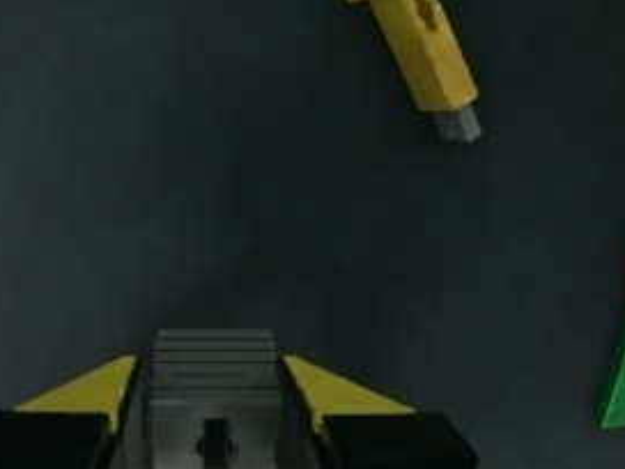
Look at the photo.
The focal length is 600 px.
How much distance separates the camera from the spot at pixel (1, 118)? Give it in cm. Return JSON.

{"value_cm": 16.7}

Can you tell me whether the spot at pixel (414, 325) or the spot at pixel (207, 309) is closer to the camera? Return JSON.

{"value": "spot at pixel (207, 309)"}

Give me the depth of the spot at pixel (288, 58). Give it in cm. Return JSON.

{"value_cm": 20.4}

